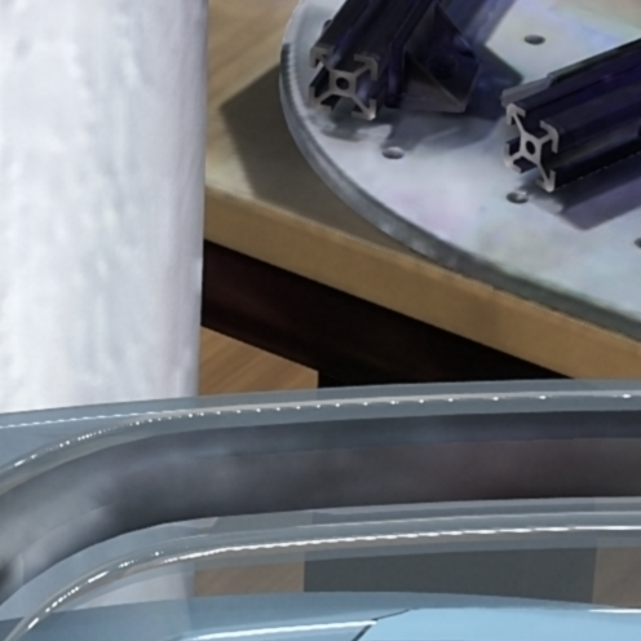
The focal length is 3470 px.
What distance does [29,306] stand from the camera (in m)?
0.496

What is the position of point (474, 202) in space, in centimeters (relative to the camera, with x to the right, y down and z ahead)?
(4.3, -3.3, 95.7)

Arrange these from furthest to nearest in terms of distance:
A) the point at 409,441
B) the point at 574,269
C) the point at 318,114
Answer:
the point at 318,114 > the point at 574,269 > the point at 409,441

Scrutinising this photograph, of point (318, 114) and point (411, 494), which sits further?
point (318, 114)

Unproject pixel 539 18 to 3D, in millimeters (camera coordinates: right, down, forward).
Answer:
(66, -91, 1045)

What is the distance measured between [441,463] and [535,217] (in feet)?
2.273

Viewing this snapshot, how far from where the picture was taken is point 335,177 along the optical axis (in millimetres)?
970

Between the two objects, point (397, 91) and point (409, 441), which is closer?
point (409, 441)

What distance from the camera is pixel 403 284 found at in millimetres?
952

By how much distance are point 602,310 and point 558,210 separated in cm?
4.6

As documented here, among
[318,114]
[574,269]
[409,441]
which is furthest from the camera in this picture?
[318,114]

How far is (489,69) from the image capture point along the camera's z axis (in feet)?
3.342

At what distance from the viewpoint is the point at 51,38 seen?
47.3 centimetres

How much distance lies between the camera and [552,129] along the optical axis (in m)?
0.940

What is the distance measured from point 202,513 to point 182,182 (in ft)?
0.804

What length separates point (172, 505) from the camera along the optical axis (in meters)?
0.260

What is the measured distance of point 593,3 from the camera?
1.054 meters

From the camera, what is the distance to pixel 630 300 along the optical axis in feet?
3.012

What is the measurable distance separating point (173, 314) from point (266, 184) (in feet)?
1.520

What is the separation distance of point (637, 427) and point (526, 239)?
0.680 meters

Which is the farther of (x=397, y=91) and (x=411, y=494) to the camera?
(x=397, y=91)

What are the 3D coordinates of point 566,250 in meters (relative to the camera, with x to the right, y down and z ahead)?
(0.067, -0.019, 0.938)
